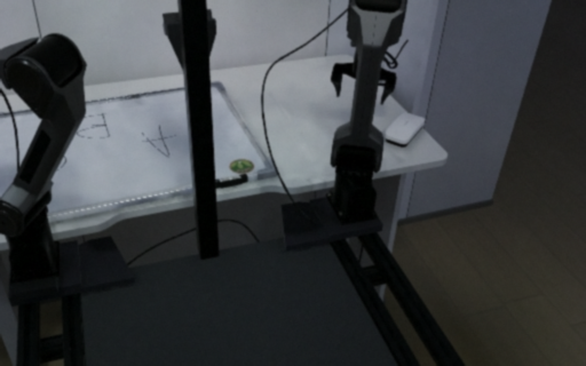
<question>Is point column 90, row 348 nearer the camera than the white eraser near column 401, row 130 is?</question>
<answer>Yes.</answer>
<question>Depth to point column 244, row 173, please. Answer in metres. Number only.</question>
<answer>1.3</answer>
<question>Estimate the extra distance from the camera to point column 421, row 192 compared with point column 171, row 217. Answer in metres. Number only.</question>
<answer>0.4</answer>
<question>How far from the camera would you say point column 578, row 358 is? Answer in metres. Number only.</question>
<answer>1.9</answer>
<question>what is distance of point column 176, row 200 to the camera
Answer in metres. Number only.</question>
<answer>1.2</answer>
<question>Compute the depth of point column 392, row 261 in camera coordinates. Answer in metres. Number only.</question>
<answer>1.2</answer>
